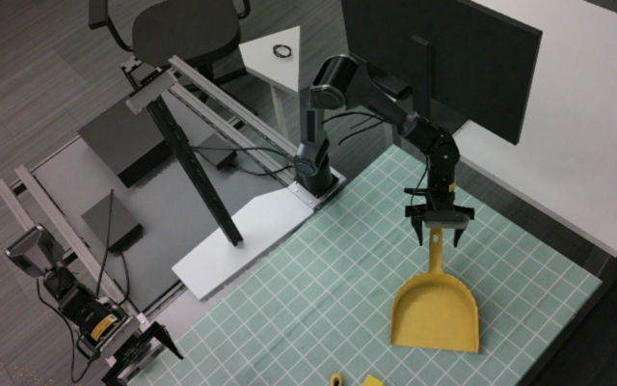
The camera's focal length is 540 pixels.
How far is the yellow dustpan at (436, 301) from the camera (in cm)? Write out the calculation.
Real size ≈ 22.9 cm
Edge pixels: (433, 348), (442, 241)
Size in pixels = √((442 − 433)² + (348 − 241)²) = 107 px
Depth = focal length × real size ÷ size in pixels = 540 × 22.9 ÷ 107 = 115.6 cm
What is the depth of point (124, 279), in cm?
139.8
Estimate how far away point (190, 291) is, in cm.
132.3
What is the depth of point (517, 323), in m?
1.134
